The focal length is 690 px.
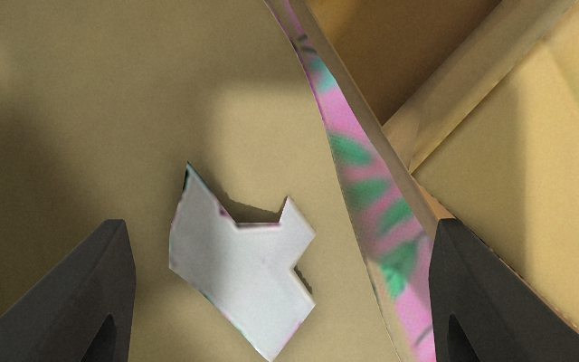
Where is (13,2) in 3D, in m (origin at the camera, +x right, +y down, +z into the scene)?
(-0.099, -0.064, 0.246)

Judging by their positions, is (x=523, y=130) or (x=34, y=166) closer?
(x=523, y=130)

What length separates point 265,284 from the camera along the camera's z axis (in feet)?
0.80

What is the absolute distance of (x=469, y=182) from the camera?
10.4 cm

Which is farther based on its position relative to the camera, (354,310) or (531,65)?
(354,310)

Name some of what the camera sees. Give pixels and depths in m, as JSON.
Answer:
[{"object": "white torn paper scrap", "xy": [241, 281], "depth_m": 0.241}]

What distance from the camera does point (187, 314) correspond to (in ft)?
0.86

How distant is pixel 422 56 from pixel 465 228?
79 millimetres

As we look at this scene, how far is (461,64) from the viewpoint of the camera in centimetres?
12.7

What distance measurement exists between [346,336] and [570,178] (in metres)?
0.17

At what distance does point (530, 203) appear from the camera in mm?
104

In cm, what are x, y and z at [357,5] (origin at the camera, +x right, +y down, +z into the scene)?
(1.7, -4.3, 17.1)

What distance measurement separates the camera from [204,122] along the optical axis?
9.80 inches

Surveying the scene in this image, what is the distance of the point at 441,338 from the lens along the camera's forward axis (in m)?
0.11

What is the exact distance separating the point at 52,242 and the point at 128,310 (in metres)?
0.16

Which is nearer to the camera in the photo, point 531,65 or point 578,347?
point 578,347

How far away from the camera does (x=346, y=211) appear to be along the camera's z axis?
25.1 cm

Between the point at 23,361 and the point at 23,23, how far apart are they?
20.4 centimetres
